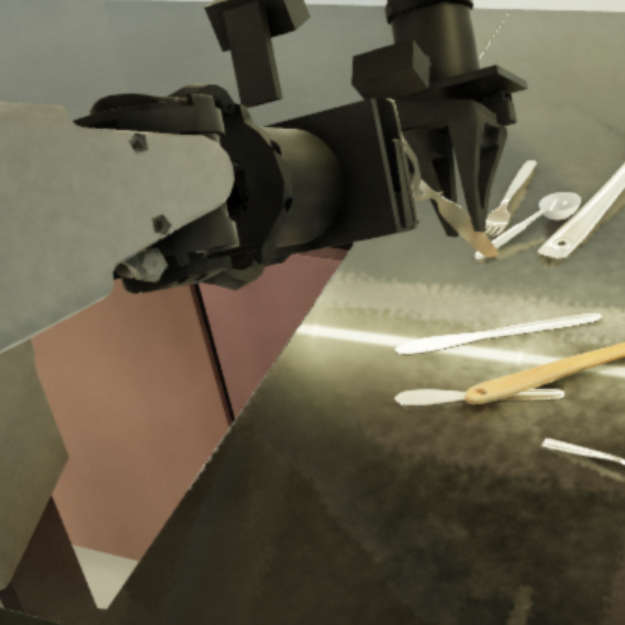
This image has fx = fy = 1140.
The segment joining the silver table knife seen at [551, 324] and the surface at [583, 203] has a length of 20.8 centimeters.
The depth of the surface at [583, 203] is 118.7 centimeters.
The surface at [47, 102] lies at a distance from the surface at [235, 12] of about 112.6 centimeters.
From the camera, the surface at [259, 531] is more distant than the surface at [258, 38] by 36.0 centimeters.
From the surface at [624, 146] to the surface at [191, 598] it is 71.4 centimeters.
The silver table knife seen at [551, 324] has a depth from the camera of 103.5 centimeters.
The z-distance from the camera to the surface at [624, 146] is 126.5 centimeters.
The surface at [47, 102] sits 161.2 centimeters from the camera.
